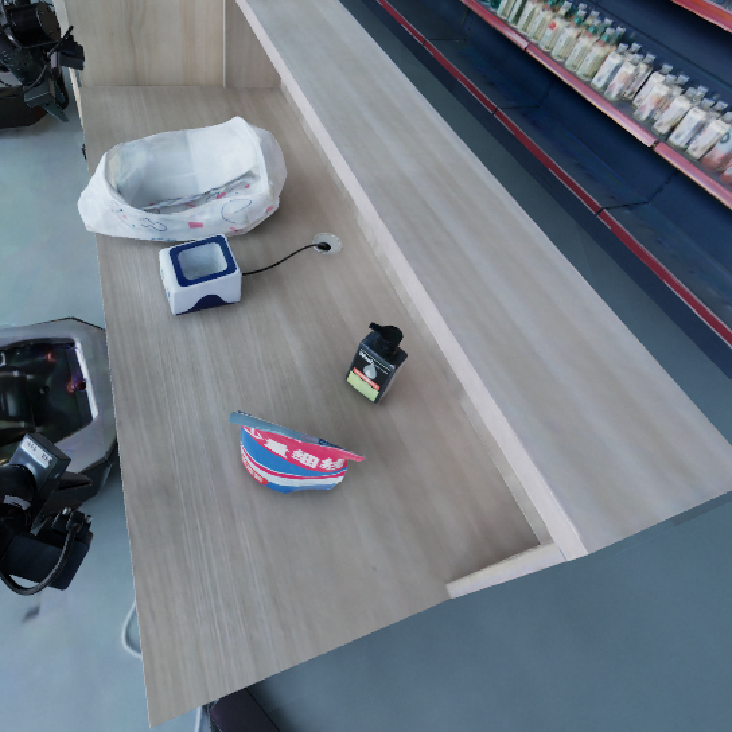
Question: Tell me the distance between the white barcode scanner box at (201, 269) and the surface at (662, 552).
Answer: Around 1598 mm

Question: Please tell me whether the white plastic shopping bag at (186, 206) or the white barcode scanner box at (201, 269) is farther from the camera.
Answer: The white plastic shopping bag

Question: How far off is the surface at (662, 552) from whoever took this picture?
Answer: Around 1563 mm

